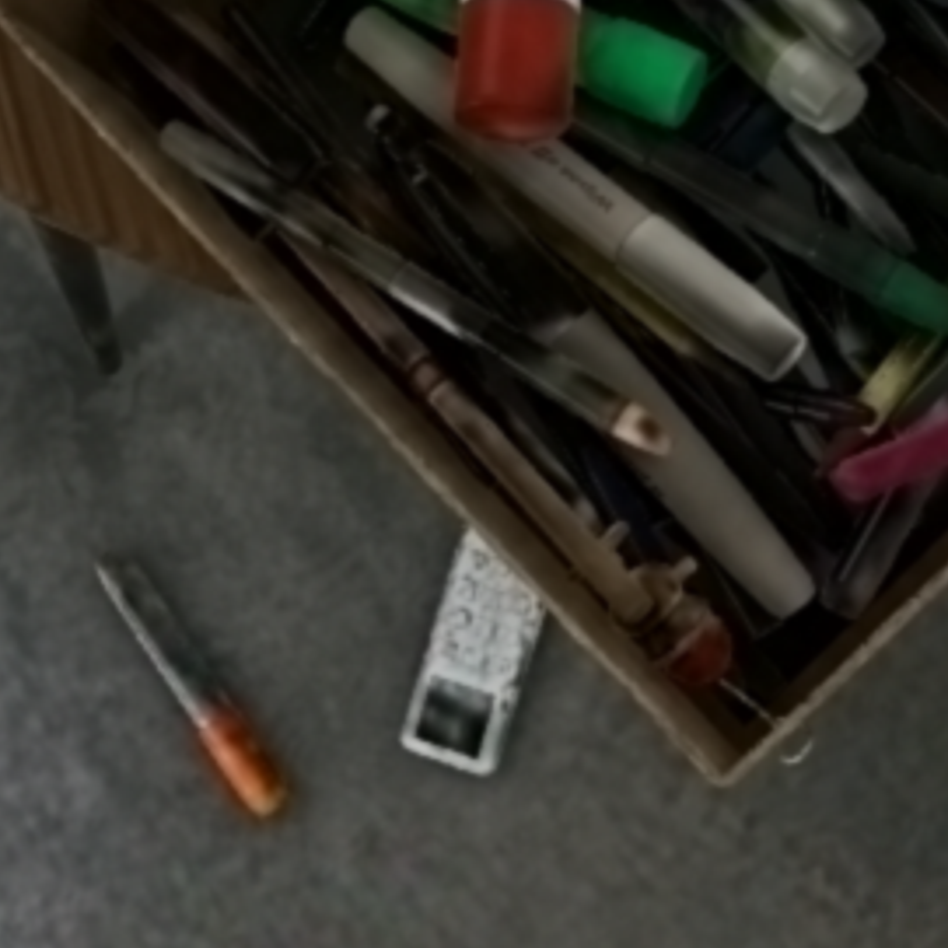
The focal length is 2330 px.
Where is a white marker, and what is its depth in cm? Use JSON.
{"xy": [610, 211], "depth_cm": 51.7}
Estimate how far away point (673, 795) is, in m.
1.02
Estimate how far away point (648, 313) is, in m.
0.52
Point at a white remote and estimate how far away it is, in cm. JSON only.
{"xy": [463, 638], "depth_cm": 104.8}
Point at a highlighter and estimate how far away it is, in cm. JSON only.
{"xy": [732, 26], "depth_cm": 52.3}
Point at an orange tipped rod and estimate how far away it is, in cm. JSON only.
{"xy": [204, 708], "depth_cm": 106.8}
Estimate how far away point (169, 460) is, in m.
1.10
